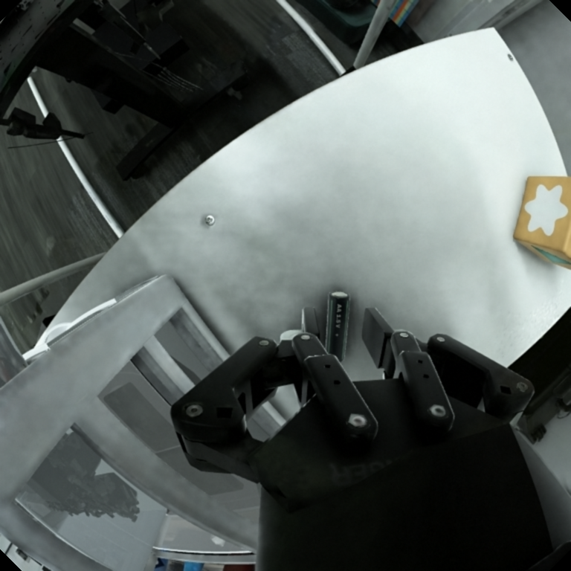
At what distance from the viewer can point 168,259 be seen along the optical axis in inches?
6.90

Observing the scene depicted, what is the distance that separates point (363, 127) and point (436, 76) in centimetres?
7.8

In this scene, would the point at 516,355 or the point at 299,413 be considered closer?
the point at 299,413

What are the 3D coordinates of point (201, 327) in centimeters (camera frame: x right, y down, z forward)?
(-5.9, 2.9, 18.0)

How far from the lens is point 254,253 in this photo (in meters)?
0.17

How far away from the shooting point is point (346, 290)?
7.03 inches

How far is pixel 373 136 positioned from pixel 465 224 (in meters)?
0.09

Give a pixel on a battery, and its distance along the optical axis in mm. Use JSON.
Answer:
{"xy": [335, 331], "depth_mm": 172}

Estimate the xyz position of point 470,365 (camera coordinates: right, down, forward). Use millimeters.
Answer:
(79, 34, 92)

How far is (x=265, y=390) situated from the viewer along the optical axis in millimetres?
115

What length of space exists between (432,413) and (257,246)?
139mm

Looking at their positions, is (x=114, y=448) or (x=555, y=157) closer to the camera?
(x=114, y=448)

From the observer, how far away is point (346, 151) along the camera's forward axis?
15.2 centimetres

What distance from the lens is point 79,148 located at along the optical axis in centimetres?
88.6

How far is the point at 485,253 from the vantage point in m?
0.17

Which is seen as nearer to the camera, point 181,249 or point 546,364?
point 181,249

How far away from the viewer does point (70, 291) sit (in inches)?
43.53

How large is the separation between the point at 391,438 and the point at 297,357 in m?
0.06
